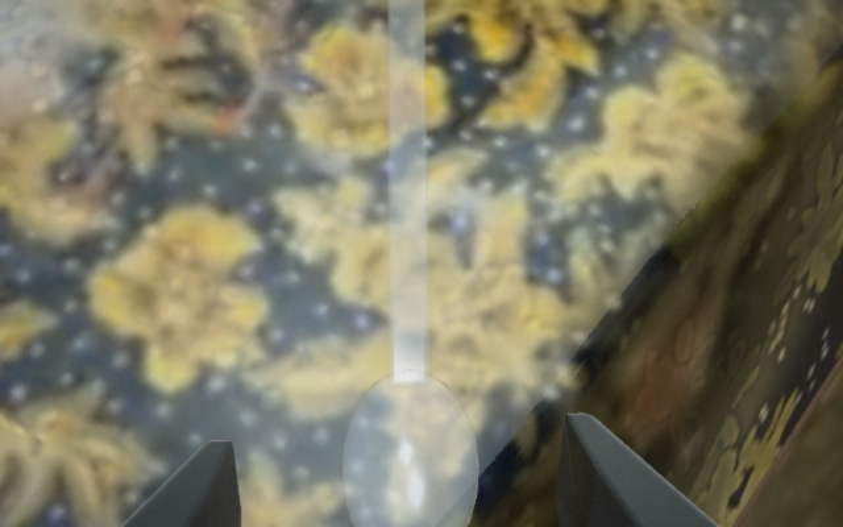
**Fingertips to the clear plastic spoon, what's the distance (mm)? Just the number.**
33

